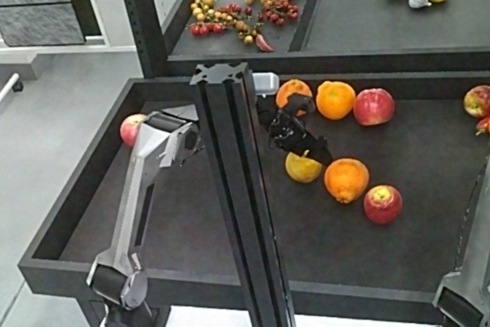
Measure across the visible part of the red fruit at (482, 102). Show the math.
Actual span ≈ 7.0 cm
Endpoints: (475, 88), (488, 114)
Span in pixels = √((488 - 475)² + (114 - 88)²) = 29 px
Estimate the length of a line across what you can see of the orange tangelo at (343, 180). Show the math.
Actual span ≈ 9.4 cm
Endpoints: (331, 193), (361, 163)
Span in pixels = √((361 - 331)² + (193 - 163)²) = 42 px
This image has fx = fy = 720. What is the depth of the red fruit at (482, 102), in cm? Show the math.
Distance from the camera = focal length × actual span / span in pixels = 720 × 7.0 / 29 = 173.8 cm
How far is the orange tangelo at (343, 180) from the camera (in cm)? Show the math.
Distance from the camera = focal length × actual span / span in pixels = 720 × 9.4 / 42 = 161.1 cm
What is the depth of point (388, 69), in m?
1.943
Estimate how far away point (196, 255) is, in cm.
163.4
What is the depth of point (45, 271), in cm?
162.4
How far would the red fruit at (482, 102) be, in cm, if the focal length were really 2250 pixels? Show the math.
Distance from the camera = focal length × actual span / span in pixels = 2250 × 7.0 / 29 = 543.1 cm
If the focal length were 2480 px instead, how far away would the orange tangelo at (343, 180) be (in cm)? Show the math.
Distance from the camera = focal length × actual span / span in pixels = 2480 × 9.4 / 42 = 555.0 cm
